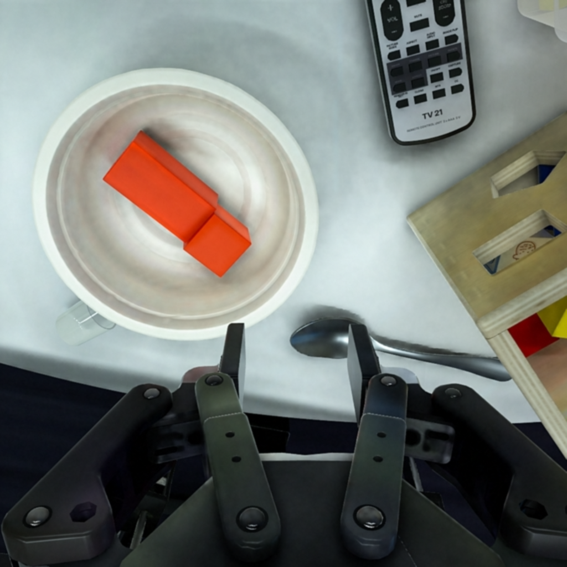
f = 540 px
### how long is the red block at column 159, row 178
Roughly 6.0 cm.

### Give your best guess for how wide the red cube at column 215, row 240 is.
The red cube at column 215, row 240: about 3.0 cm.

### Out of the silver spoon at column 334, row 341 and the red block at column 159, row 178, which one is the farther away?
It's the silver spoon.

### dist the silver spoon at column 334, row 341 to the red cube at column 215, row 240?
~12.8 cm

